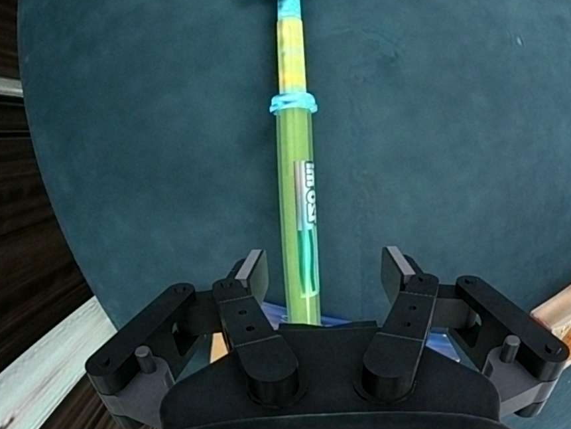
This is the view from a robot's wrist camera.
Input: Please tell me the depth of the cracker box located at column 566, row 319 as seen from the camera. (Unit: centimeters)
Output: 18.9cm.
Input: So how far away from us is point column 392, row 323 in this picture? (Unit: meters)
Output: 0.074m.
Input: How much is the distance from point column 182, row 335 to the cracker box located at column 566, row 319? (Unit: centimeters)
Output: 34.1cm.
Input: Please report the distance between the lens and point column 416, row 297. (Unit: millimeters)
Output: 85mm.
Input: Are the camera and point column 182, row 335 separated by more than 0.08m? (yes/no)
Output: Yes.
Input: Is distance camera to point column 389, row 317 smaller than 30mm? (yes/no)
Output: No.
